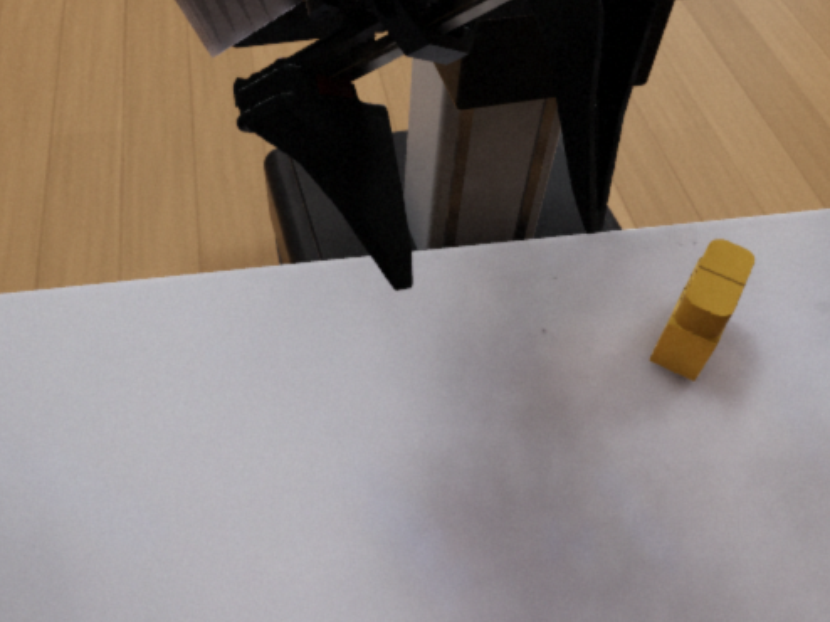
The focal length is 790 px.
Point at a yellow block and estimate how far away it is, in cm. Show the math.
Position in the image: (699, 310)
Edge pixels: (672, 371), (736, 244)
Span in pixels = sqrt((736 - 672)**2 + (371 - 244)**2) = 142 px
Actual span ~ 8.3 cm
Distance = focal length * actual span / span in pixels = 790 * 8.3 / 142 = 46.2 cm
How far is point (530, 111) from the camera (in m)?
0.979
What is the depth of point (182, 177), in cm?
162.3
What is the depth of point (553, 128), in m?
1.014
